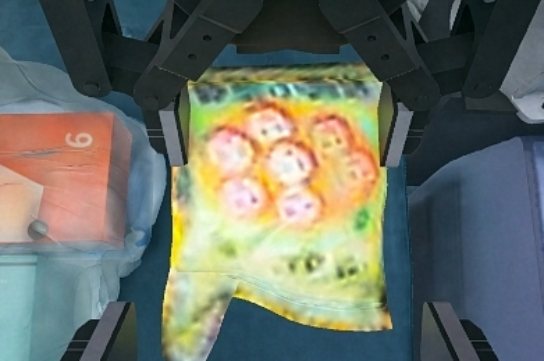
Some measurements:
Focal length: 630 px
Relative to my fingertips, how far to the side is the yellow green snack packet seen at (299, 239) in meters?
0.008 to the right
My fingers vs point (413, 120): how far apart, left to right in meters?
0.048 to the right
What advance is still needed to bring the fingertips level with the yellow green snack packet seen at (299, 239) in meters?
0.034
Along the gripper's pointing direction, would point (413, 120) lie beyond a 0.09m advance?
No.
Along the direction of approach, how far does point (170, 103) lie ahead of the tips in meters?
0.034
Is the gripper to the left of point (170, 103) in the image?
No.
camera image wise should i go up or down to be aiming at point (170, 103)
up
Distance the end effector must still advance to draw even with point (277, 174) in meters?
0.047
